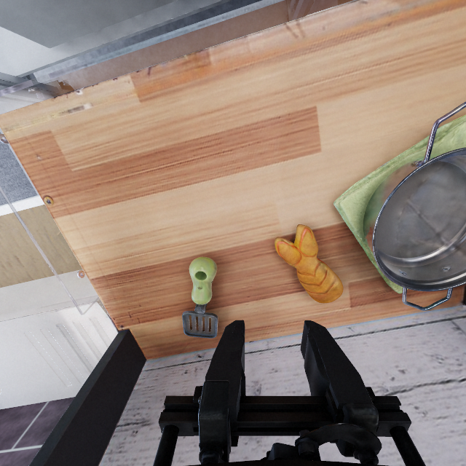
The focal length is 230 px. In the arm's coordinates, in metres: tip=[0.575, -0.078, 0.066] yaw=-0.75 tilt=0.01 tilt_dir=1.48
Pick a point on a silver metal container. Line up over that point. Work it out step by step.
Silver metal container: pixel (449, 240)
Going straight down, the gripper lands at: (265, 267)
Gap right in the image ≈ 0.149 m
Gap up in the image ≈ 0.031 m
Image right, in the arm's axes = (cos(yaw), sin(yaw)) = (cos(-0.75), sin(-0.75)) = (0.732, -0.682)
Image up, in the arm's axes = (-sin(yaw), cos(yaw)) = (0.682, 0.732)
Move = gap right × image right + gap up × image up = 0.149 × (0.732, -0.682) + 0.031 × (0.682, 0.732) = (0.130, -0.079) m
Target = tip + move = (0.575, -0.078) + (0.130, -0.079) = (0.705, -0.157) m
Length of the move = √(0.130² + (-0.079)²) = 0.152 m
Lined up to begin with (within 0.02 m)? 0.152 ≥ 0.02, so no
